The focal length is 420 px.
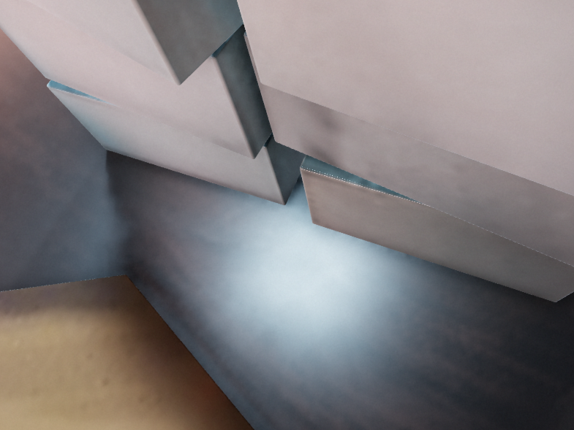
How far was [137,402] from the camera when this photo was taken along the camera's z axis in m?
0.220

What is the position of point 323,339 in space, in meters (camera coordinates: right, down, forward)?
(0.020, 0.066, 0.222)

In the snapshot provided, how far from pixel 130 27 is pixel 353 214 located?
0.133 m

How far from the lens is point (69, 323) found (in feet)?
0.803

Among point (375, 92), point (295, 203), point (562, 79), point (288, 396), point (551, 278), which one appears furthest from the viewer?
point (295, 203)

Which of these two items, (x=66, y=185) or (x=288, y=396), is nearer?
(x=288, y=396)

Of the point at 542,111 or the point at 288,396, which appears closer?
the point at 542,111

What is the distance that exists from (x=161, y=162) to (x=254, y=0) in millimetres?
193

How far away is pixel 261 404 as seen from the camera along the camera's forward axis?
0.213 m

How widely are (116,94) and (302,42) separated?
139mm

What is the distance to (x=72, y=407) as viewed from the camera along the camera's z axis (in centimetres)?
22.4

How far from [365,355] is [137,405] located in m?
0.120

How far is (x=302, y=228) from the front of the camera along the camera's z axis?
0.252 m

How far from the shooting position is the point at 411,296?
0.225 metres

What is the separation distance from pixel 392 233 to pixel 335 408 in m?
0.093

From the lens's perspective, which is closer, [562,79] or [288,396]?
[562,79]

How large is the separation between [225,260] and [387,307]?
97 millimetres

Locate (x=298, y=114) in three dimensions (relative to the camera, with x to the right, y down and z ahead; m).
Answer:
(0.005, -0.040, 0.170)

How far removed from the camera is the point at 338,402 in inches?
8.17

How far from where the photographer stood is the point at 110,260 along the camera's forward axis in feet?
0.862

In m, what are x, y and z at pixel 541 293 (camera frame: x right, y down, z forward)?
(0.130, 0.040, 0.208)

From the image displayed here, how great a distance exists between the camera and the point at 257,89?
176mm

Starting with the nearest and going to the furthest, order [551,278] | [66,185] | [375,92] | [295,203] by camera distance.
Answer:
1. [375,92]
2. [551,278]
3. [295,203]
4. [66,185]
